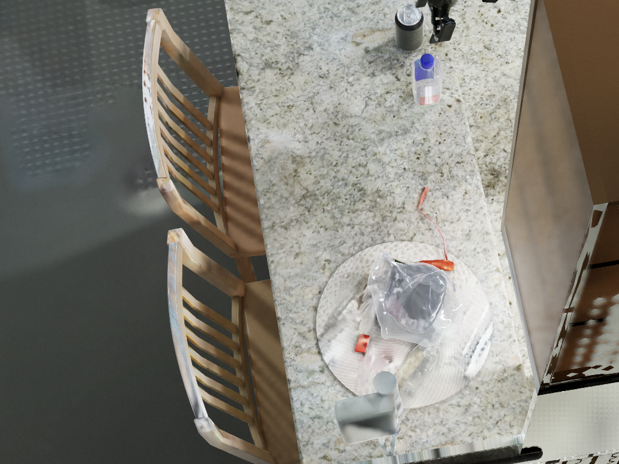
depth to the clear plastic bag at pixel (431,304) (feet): 10.5
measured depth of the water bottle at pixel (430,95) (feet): 11.0
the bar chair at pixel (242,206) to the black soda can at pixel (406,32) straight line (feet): 2.1
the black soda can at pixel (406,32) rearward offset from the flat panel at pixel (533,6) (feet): 4.6
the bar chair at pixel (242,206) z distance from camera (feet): 12.2
